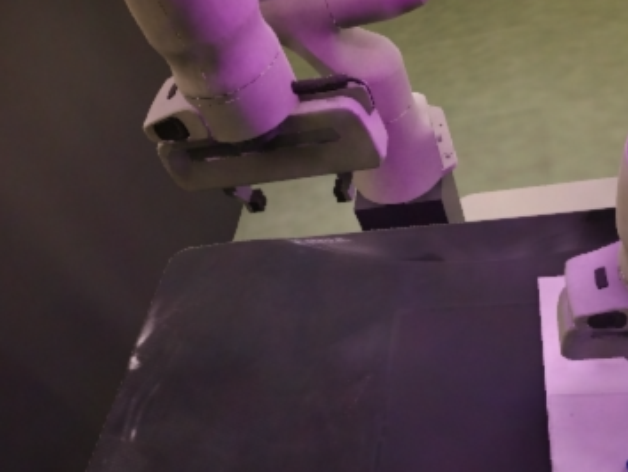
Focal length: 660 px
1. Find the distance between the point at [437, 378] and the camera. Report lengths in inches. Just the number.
31.0
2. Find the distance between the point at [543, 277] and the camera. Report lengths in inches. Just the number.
32.2
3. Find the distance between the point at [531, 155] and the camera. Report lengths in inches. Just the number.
78.1
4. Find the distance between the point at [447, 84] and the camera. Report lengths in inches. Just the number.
92.5
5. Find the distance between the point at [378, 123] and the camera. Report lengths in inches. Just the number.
21.7
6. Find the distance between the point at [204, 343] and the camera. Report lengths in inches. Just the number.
37.5
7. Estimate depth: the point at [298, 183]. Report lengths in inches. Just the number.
89.4
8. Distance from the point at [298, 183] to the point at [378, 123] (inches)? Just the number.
67.9
